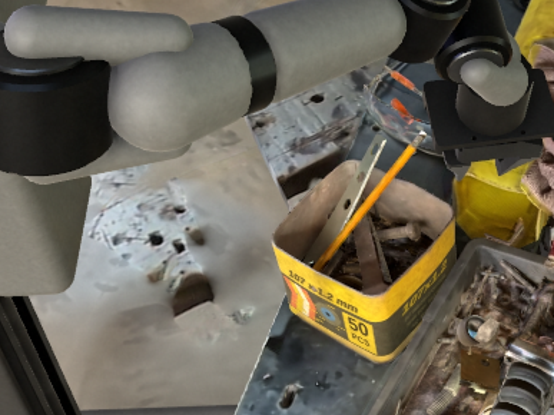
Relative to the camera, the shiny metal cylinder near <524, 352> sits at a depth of one hundred twelve centimetres.
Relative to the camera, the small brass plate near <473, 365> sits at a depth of one hundred thirteen centimetres.
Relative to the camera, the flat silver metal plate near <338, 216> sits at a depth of one hundred twenty centimetres.
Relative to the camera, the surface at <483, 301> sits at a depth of one hundred twenty centimetres.
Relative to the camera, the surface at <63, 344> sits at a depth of two hundred thirty-eight centimetres.
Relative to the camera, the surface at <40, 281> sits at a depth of one hundred twenty-six centimetres.
